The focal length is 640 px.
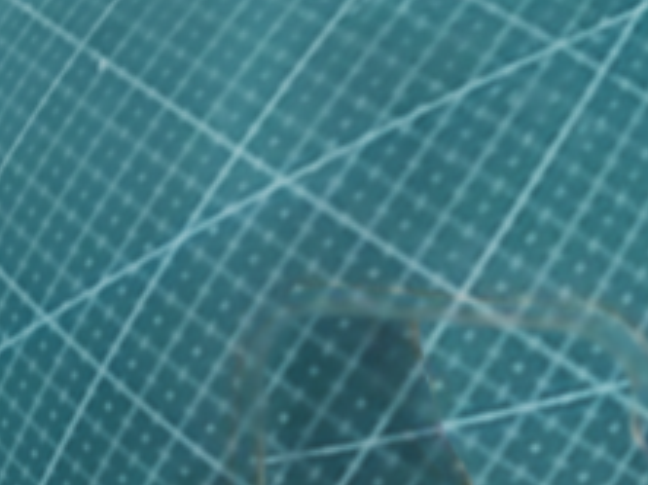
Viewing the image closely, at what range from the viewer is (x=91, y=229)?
0.127 m

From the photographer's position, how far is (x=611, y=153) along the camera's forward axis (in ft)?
0.350

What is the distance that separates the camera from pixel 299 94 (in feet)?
0.399

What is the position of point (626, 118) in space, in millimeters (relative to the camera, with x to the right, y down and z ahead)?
(55, -23, 107)

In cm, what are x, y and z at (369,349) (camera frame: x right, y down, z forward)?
(0.8, 1.8, 11.0)

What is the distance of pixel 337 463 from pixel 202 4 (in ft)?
0.314

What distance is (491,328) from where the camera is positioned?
0.349 ft

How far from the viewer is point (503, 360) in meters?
0.105

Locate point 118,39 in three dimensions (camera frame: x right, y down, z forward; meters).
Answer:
(-0.047, -0.044, 0.134)

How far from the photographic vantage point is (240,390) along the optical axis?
0.114 meters

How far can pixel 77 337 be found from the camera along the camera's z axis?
12.4 cm

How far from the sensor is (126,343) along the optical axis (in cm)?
12.1

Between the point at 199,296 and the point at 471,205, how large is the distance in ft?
0.172

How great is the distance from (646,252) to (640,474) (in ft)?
0.129

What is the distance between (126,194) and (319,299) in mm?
45

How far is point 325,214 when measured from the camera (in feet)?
0.381
